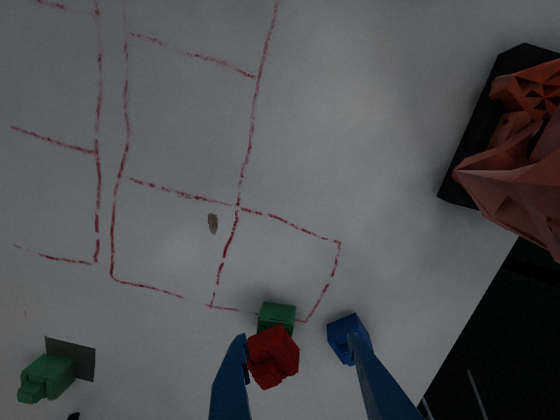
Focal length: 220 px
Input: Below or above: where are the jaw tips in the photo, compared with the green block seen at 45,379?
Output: Above
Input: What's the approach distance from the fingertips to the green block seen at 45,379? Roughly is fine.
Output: Approximately 6 cm
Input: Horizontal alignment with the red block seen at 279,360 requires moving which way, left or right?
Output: Left
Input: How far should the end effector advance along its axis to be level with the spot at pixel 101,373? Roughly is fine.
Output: Approximately 8 cm
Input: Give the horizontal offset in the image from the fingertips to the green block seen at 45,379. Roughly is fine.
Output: Left: 27 cm
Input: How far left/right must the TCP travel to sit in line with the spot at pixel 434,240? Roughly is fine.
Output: Right: 10 cm
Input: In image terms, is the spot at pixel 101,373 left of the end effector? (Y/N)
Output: Y
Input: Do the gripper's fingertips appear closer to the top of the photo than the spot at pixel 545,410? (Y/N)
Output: Y
